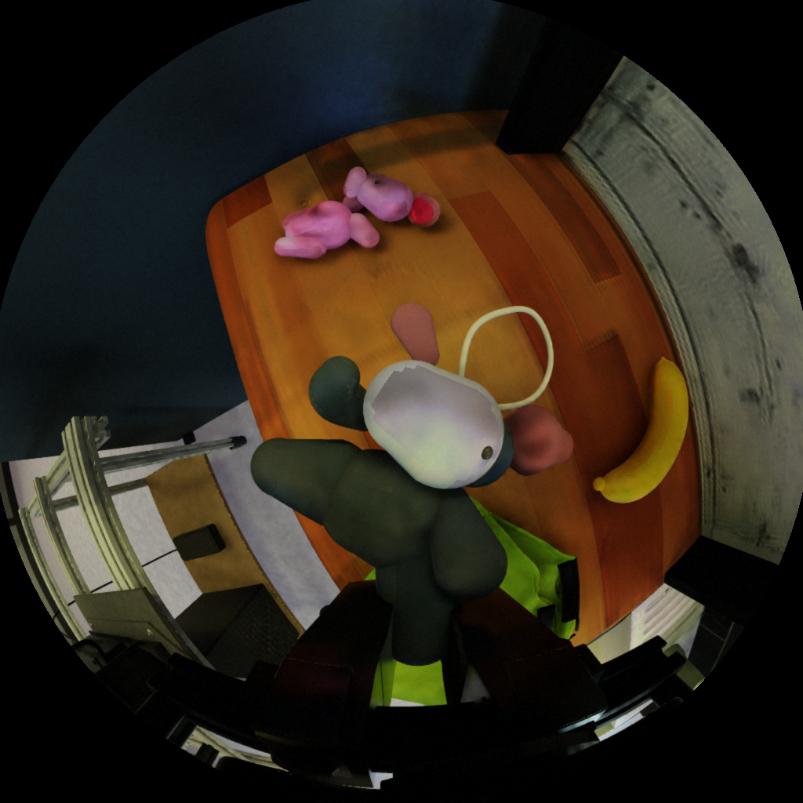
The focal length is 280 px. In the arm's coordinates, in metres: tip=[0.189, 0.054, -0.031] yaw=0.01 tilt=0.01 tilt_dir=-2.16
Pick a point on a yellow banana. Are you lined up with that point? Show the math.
Yellow banana: pixel (630, 488)
Where the gripper would land: (412, 537)
Error right in the image ≈ 0.104 m
Error up in the image ≈ 0.013 m
Image right, in the arm's axes = (cos(yaw), sin(yaw)) = (cos(0.01), sin(0.01)) = (1.000, 0.010)
Image up, in the arm's axes = (-sin(yaw), cos(yaw)) = (-0.010, 1.000)
Move = error right × image right + error up × image up = 0.104 × (1.000, 0.010) + 0.013 × (-0.010, 1.000) = (0.104, 0.014) m
New position = tip + move = (0.189, 0.054) + (0.104, 0.014) = (0.293, 0.068) m
Distance to move = √(0.104² + 0.014²) = 0.105 m
Lined up (within 0.02 m)? 0.105 ≥ 0.02, so no
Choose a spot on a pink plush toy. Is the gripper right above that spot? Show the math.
Pink plush toy: pixel (330, 227)
Where the gripper would land: (412, 537)
Error right in the image ≈ -0.036 m
Error up in the image ≈ 0.132 m
Image right, in the arm's axes = (cos(yaw), sin(yaw)) = (cos(0.01), sin(0.01)) = (1.000, 0.010)
Image up, in the arm's axes = (-sin(yaw), cos(yaw)) = (-0.010, 1.000)
Move = error right × image right + error up × image up = -0.036 × (1.000, 0.010) + 0.132 × (-0.010, 1.000) = (-0.037, 0.132) m
New position = tip + move = (0.189, 0.054) + (-0.037, 0.132) = (0.152, 0.186) m
Distance to move = √((-0.037)² + 0.132²) = 0.137 m
Lined up (within 0.02 m)? 0.137 ≥ 0.02, so no
